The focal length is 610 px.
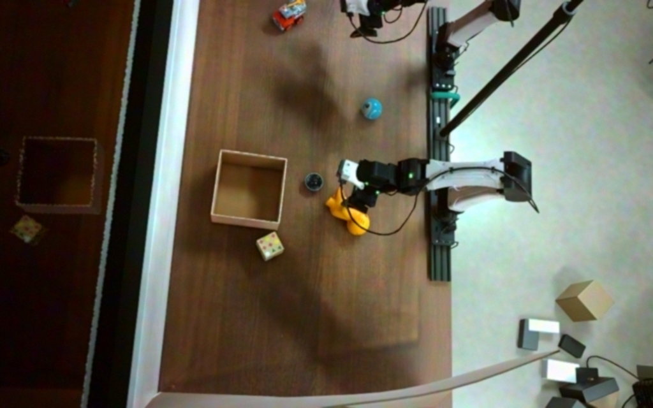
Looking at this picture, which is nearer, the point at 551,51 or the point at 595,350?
the point at 595,350

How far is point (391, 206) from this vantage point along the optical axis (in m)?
1.80

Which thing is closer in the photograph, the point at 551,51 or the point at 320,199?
the point at 320,199

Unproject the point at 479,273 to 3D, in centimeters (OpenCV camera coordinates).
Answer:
(64.9, 29.6, 256.7)

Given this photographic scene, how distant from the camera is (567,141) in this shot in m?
2.78

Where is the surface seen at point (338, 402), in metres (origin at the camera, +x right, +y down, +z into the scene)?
(0.019, 0.327, 0.997)

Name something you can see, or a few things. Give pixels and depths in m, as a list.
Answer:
- open box (259, 201): 1.741 m
- patterned cube (271, 248): 1.660 m

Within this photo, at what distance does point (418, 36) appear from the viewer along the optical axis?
6.400ft

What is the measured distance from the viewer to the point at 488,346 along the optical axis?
2.50 m

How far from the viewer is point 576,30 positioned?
2.93 m

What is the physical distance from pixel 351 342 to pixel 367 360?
0.07 m

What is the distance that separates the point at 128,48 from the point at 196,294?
742 mm

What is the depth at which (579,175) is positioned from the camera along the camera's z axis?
2.75m

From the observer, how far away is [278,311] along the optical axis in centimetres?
167.8

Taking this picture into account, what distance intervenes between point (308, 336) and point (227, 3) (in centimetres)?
104.0

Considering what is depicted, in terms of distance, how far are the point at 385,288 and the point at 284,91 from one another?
66.1cm

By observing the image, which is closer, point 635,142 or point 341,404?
point 341,404

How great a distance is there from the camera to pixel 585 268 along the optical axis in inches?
104.08
